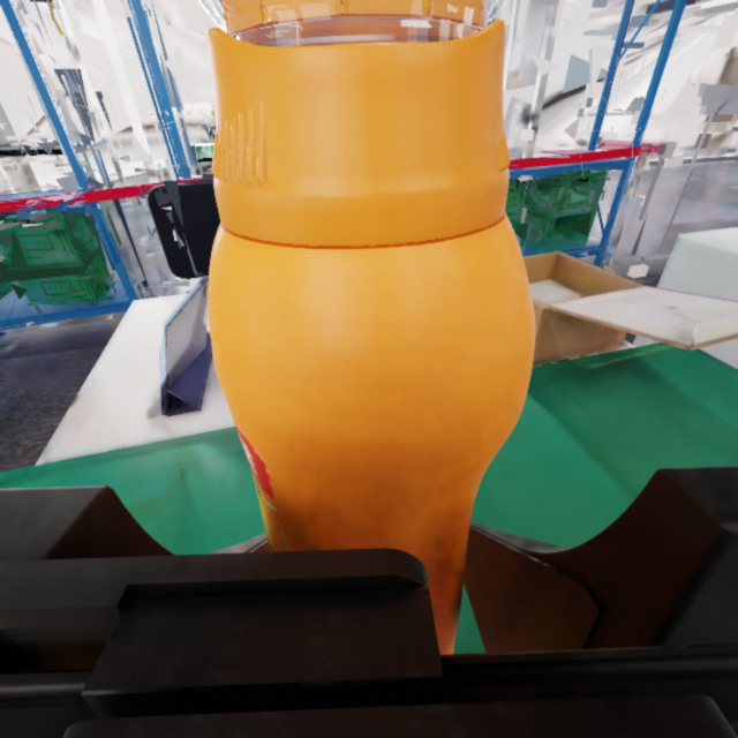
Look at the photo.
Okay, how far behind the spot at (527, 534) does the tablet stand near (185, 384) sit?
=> 200 millimetres.
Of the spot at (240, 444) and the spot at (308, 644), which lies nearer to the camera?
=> The spot at (308, 644).
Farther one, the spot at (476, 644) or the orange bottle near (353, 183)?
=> The spot at (476, 644).
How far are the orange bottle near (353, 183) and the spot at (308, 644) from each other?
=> 53 millimetres.
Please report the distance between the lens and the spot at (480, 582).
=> 122 millimetres.
